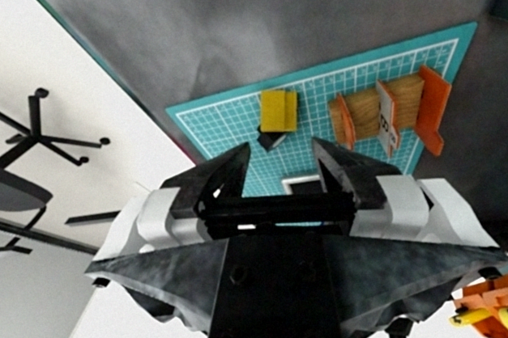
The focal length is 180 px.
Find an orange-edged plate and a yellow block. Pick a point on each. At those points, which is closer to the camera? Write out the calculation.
Orange-edged plate: pixel (435, 109), depth ≈ 15.6 cm
Yellow block: pixel (274, 103), depth ≈ 18.2 cm
Depths: 15.6 < 18.2
Closer: orange-edged plate
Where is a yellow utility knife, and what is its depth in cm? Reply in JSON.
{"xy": [465, 314], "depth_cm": 29.8}
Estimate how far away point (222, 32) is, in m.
0.154
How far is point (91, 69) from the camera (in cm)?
91.1
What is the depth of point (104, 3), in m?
0.142
